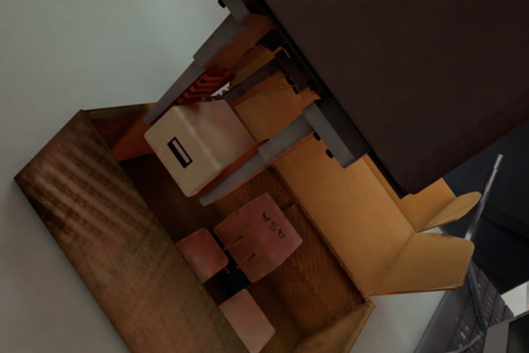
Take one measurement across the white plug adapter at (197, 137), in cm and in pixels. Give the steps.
Physical span ≈ 3.4 cm
Edges: (175, 105), (222, 171)
Apparent span = √((222 - 175)² + (171 - 105)²) = 81 px
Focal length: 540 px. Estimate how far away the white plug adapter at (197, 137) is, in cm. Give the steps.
Depth = focal length · physical span / apparent span = 540 · 3.4 / 81 = 22.7 cm
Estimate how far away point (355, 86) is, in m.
0.183
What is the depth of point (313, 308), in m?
0.360
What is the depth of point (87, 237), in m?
0.249
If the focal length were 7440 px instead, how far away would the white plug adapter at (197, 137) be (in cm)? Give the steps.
Depth = focal length · physical span / apparent span = 7440 · 3.4 / 81 = 312.3 cm
